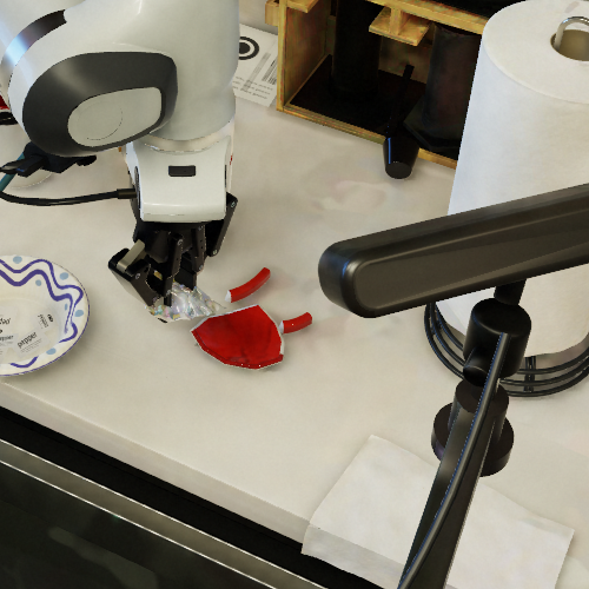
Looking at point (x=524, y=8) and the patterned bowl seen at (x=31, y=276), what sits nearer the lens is point (x=524, y=8).
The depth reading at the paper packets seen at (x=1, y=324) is 48.0 inches.
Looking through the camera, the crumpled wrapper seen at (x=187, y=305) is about 44.7 inches away.
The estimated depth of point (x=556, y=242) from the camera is 22.2 inches.
